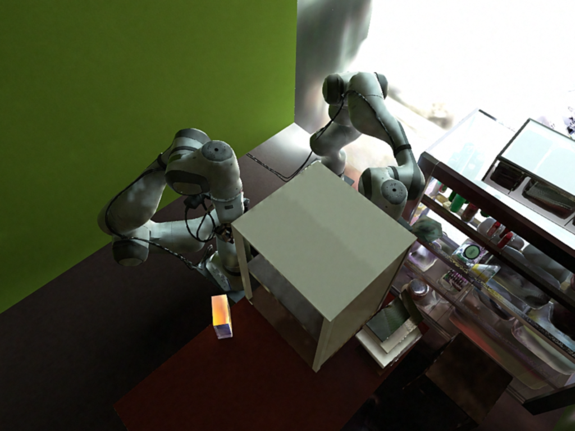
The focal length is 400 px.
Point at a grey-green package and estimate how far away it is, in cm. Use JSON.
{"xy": [429, 233], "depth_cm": 168.9}
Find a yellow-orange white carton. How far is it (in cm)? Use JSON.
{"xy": [220, 306], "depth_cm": 115.9}
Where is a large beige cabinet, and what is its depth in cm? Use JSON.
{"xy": [301, 244], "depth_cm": 87.8}
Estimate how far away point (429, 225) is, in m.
1.709
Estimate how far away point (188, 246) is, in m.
1.319
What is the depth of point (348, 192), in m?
0.958
